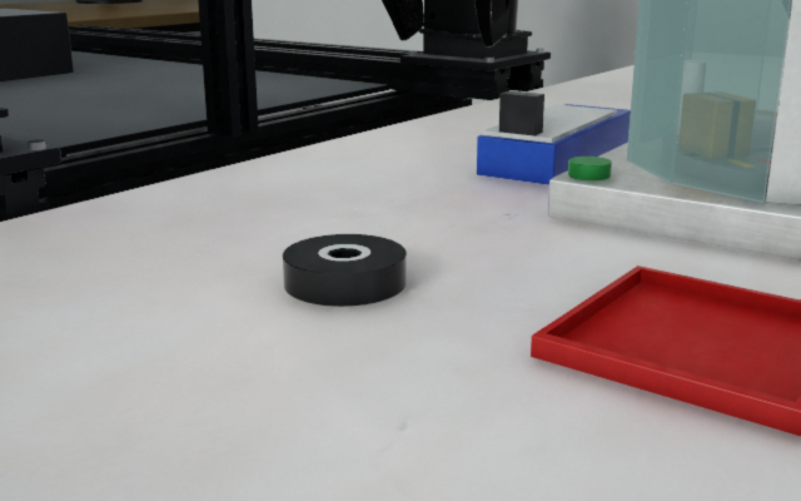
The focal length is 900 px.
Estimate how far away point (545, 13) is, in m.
1.335
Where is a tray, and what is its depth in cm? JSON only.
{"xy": [673, 337], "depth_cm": 32.0}
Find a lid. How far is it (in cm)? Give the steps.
Pixel: (304, 266)
Edge pixels: (282, 270), (406, 270)
Apparent span = 406 - 282 = 124 px
True span ≈ 5.1 cm
Distance from the camera = focal length * true span / apparent span = 900 * 5.1 / 124 = 37.0 cm
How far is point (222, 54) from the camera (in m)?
0.707
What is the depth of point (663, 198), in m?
0.433
